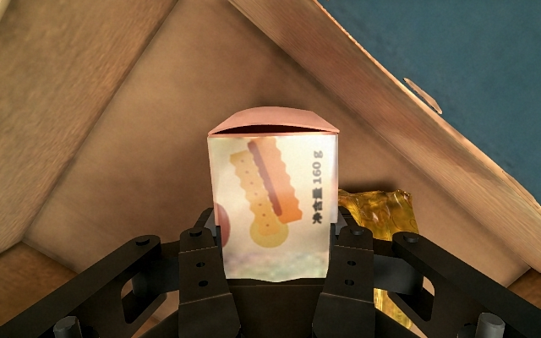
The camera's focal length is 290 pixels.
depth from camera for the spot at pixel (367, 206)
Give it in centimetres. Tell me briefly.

19.9 cm from the camera.

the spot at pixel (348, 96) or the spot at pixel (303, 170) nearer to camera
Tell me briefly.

It's the spot at pixel (303, 170).

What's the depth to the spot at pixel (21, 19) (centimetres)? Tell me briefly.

Estimated at 10.1 cm.

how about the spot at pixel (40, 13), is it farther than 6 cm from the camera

Yes.

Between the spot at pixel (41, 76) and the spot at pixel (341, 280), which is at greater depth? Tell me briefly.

The more distant is the spot at pixel (41, 76).

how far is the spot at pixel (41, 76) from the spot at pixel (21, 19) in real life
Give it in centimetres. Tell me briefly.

I'd say 3.4 cm.

